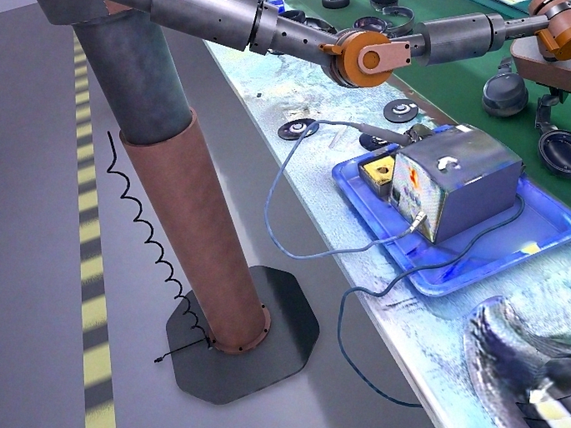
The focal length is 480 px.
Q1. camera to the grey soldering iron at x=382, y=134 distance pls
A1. about 838 mm

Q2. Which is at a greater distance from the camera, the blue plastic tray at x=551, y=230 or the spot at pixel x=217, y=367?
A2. the spot at pixel x=217, y=367

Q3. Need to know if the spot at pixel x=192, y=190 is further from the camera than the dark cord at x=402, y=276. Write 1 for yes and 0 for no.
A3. 1

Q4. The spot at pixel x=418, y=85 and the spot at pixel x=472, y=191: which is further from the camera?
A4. the spot at pixel x=418, y=85

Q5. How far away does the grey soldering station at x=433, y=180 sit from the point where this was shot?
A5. about 743 mm

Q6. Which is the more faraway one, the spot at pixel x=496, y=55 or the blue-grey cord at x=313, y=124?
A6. the spot at pixel x=496, y=55

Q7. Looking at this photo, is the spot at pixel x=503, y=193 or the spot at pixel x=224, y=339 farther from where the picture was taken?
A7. the spot at pixel x=224, y=339

